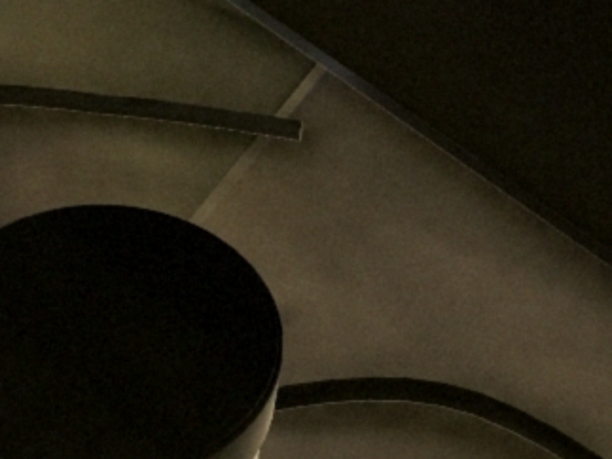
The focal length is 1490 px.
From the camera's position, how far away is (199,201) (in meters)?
0.332

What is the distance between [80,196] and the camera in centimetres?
32.8

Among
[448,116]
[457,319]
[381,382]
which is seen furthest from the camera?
[448,116]

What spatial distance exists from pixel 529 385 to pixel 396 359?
0.092ft

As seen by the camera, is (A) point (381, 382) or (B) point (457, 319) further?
(B) point (457, 319)

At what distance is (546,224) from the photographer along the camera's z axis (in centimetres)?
34.1

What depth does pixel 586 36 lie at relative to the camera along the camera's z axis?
0.881ft

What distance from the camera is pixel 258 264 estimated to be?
1.052 ft

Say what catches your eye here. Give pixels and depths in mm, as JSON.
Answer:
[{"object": "black cord", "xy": [273, 126], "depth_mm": 344}]

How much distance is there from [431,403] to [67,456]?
0.417 feet

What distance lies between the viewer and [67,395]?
0.176 metres

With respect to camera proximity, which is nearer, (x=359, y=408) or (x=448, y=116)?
(x=359, y=408)

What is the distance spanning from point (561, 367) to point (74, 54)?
0.139m

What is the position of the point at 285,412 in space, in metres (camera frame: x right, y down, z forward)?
(-0.004, 0.036, 0.294)

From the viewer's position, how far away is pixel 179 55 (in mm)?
366

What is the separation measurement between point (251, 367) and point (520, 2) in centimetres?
12.1

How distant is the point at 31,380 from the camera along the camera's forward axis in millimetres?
177

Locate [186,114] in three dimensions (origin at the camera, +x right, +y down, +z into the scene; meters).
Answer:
(-0.027, -0.026, 0.345)
